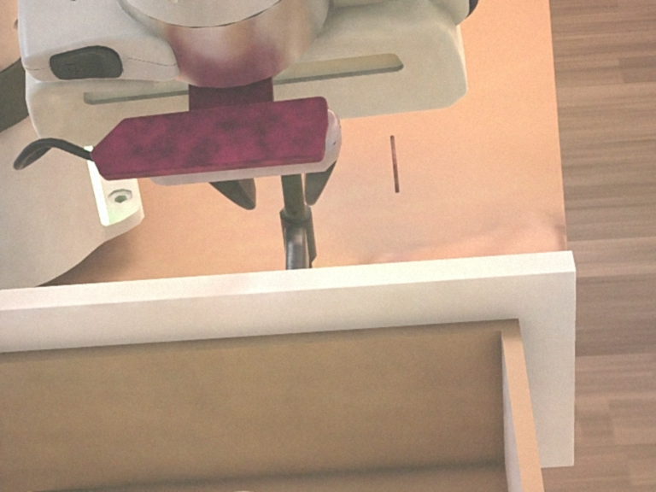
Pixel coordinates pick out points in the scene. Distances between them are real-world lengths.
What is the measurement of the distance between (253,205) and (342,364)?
0.098 meters

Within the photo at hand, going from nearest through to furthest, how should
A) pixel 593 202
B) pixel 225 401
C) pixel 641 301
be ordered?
1. pixel 225 401
2. pixel 641 301
3. pixel 593 202

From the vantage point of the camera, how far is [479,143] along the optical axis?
3.582 ft

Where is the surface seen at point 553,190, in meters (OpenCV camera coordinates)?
(0.149, -0.037, 1.041)

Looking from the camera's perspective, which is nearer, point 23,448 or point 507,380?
point 507,380

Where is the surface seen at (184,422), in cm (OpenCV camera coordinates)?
(-7.9, 9.7, 87.3)

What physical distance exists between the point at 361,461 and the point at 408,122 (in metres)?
0.313

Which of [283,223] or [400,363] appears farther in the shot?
[283,223]

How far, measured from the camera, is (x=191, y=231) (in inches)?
40.96

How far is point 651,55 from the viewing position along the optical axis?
265.7 cm

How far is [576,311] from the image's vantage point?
215.0 cm

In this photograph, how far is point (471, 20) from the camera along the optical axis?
1.227 meters

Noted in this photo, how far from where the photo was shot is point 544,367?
2.825 feet

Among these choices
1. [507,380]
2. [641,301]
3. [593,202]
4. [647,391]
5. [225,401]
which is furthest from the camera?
[593,202]

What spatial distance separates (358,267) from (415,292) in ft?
0.112

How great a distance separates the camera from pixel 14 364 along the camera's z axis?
0.847 m

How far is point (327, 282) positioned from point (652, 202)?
1575 mm

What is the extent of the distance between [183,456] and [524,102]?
0.395 meters

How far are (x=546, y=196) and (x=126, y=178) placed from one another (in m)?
0.439

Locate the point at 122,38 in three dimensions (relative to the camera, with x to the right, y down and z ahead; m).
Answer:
(-0.083, -0.083, 0.635)

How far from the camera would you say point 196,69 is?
645 mm

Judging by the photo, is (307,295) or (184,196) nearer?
(307,295)

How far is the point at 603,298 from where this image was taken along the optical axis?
2.167 m
